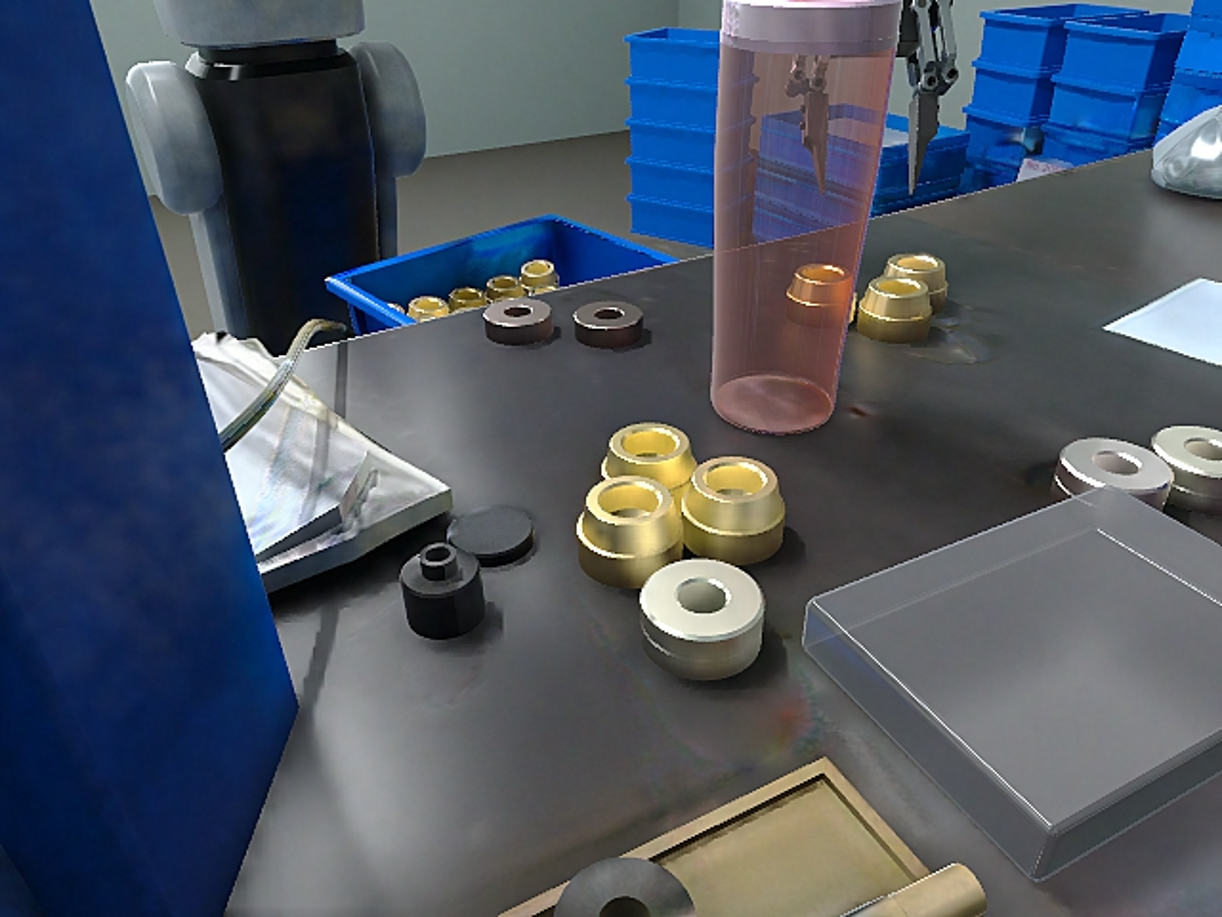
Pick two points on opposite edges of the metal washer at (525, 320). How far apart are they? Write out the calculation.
True size ≈ 3.8 cm
Opposite edges: (485, 325), (551, 318)
Size in pixels = √((551 − 485)² + (325 − 318)²) = 66 px
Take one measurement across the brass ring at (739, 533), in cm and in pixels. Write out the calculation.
True size ≈ 3.9 cm
Opposite edges: (682, 511), (784, 511)
Size in pixels = 784 − 682 = 102 px
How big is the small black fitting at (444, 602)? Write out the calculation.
True size ≈ 3.3 cm
Opposite edges: (434, 544), (451, 637)
Size in pixels = √((451 − 434)² + (637 − 544)²) = 95 px
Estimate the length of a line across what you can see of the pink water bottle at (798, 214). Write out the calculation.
True size ≈ 6.5 cm
Opposite edges: (714, 211), (868, 218)
Size in pixels = √((868 − 714)² + (218 − 211)²) = 154 px
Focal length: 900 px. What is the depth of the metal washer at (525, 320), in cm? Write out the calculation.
Distance = focal length × true size ÷ size in pixels = 900 × 3.8 ÷ 66 = 51.8 cm
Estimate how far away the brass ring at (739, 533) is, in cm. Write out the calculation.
Distance = focal length × true size ÷ size in pixels = 900 × 3.9 ÷ 102 = 34.4 cm
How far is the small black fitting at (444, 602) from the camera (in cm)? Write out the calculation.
Distance = focal length × true size ÷ size in pixels = 900 × 3.3 ÷ 95 = 31.3 cm
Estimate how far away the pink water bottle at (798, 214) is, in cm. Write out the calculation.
Distance = focal length × true size ÷ size in pixels = 900 × 6.5 ÷ 154 = 38.0 cm
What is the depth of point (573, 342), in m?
0.519
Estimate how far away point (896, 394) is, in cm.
45.8
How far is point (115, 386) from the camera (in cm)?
18.5
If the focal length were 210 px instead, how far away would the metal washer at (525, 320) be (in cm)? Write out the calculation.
Distance = focal length × true size ÷ size in pixels = 210 × 3.8 ÷ 66 = 12.1 cm
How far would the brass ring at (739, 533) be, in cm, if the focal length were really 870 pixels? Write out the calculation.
Distance = focal length × true size ÷ size in pixels = 870 × 3.9 ÷ 102 = 33.3 cm
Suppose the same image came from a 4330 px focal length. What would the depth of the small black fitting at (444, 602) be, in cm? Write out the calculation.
Distance = focal length × true size ÷ size in pixels = 4330 × 3.3 ÷ 95 = 150.4 cm
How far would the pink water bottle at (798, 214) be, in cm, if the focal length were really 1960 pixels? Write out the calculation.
Distance = focal length × true size ÷ size in pixels = 1960 × 6.5 ÷ 154 = 82.7 cm
